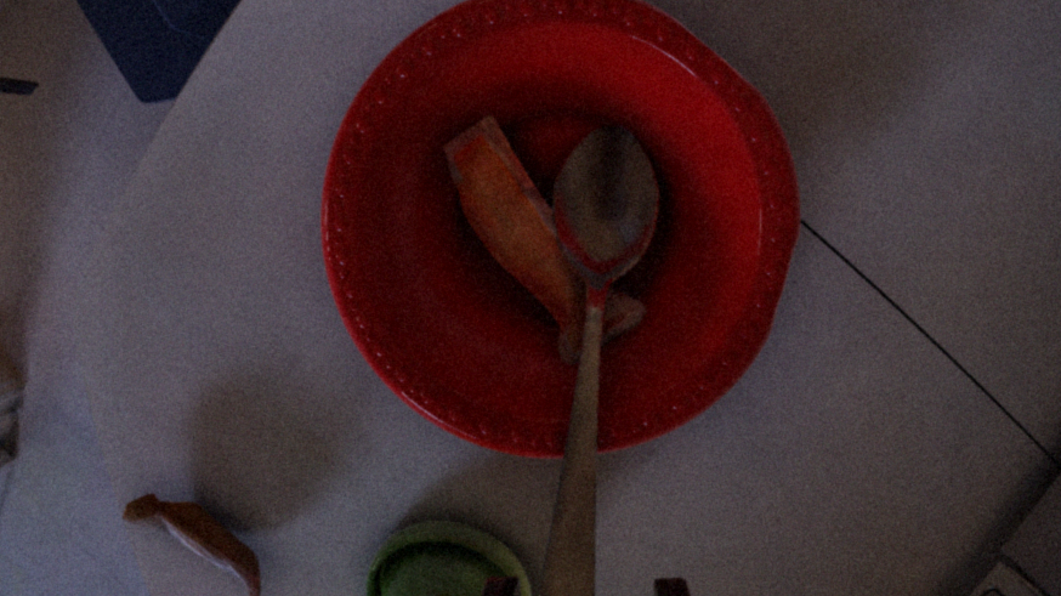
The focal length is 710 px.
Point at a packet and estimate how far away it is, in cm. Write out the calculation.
Pixel: (520, 250)
Endpoints: (497, 260), (553, 226)
Span in the image = √((553 - 497)² + (260 - 226)²) = 66 px
Physical span ≈ 2.3 cm
Depth = focal length · physical span / span in the image = 710 · 2.3 / 66 = 24.7 cm
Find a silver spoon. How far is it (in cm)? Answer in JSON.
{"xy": [600, 250], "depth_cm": 25.4}
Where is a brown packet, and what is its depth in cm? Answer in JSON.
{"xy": [177, 524], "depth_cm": 24.9}
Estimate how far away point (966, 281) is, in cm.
26.7
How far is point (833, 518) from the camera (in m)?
0.281
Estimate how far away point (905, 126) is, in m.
0.258
